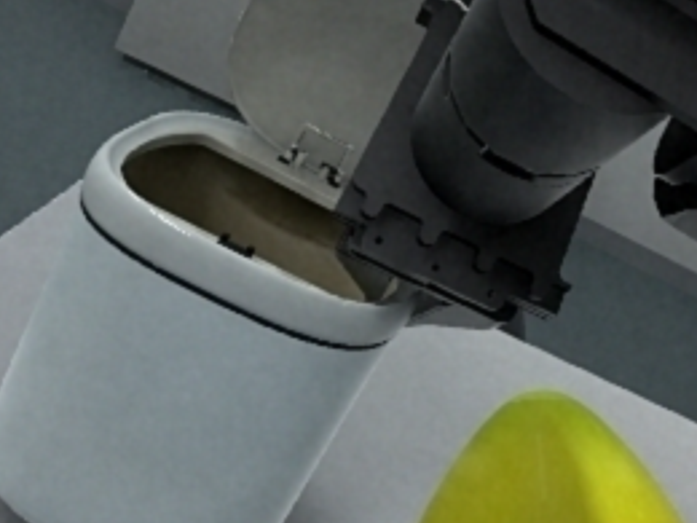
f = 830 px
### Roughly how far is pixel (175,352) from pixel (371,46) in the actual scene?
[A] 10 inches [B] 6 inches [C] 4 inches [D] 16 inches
B

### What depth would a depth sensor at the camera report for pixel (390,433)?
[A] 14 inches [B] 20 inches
B

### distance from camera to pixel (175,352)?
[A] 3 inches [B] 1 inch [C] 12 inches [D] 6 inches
C

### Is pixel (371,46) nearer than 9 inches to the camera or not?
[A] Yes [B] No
B

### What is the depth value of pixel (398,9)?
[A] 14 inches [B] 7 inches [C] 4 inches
A

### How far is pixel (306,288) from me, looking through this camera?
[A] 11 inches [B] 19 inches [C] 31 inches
A

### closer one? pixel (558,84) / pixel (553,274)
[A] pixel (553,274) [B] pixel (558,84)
B

